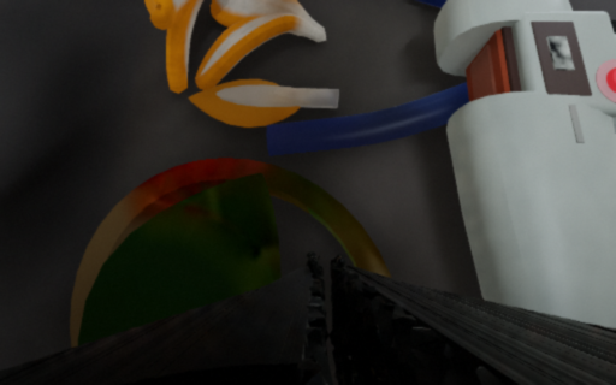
What's the distance from my viewpoint to the blue curved tube seen at 408,112? 95 mm.
Depth reading at the surface at 561,114? 66 mm.
is the surface at 178,337 more distant from the lens than the tape roll seen at 209,176 No.
